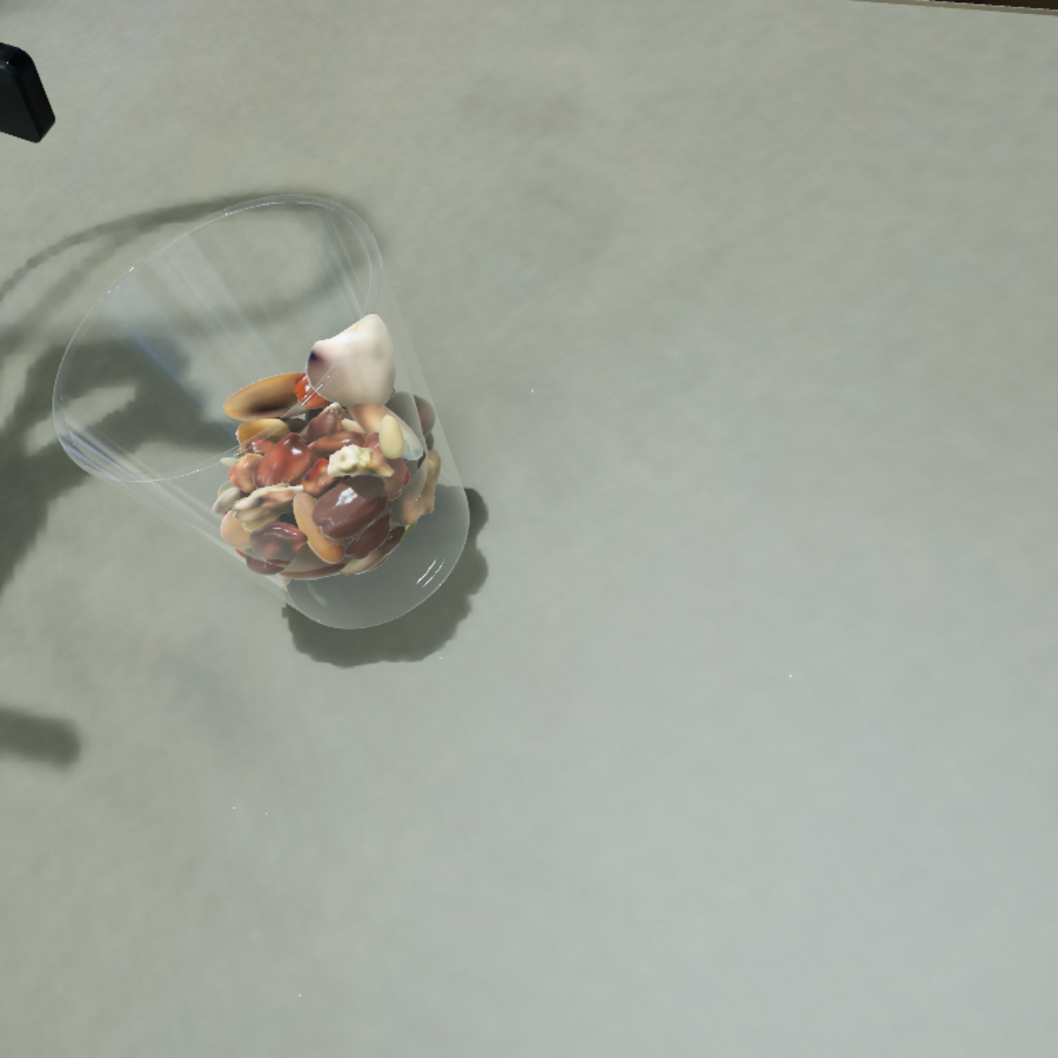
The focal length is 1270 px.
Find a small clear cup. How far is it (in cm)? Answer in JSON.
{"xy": [232, 299], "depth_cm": 29.2}
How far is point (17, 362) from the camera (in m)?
0.43
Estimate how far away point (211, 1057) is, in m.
0.26
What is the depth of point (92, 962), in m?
0.28
